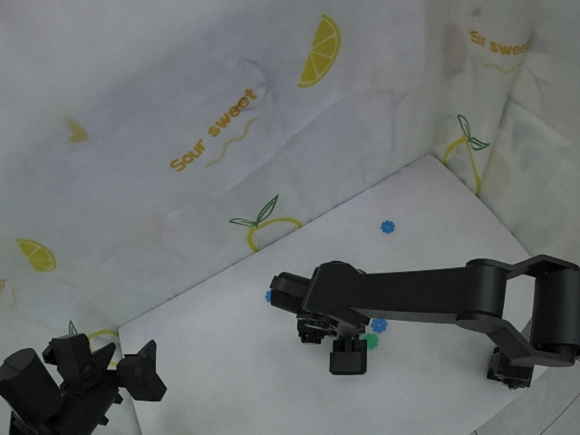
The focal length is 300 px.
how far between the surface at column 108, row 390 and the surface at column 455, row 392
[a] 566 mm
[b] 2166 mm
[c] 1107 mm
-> a
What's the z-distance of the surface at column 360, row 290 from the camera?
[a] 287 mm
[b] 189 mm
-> a
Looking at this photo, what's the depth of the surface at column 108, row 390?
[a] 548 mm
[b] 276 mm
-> b
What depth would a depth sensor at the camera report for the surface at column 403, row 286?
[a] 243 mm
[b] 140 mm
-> a
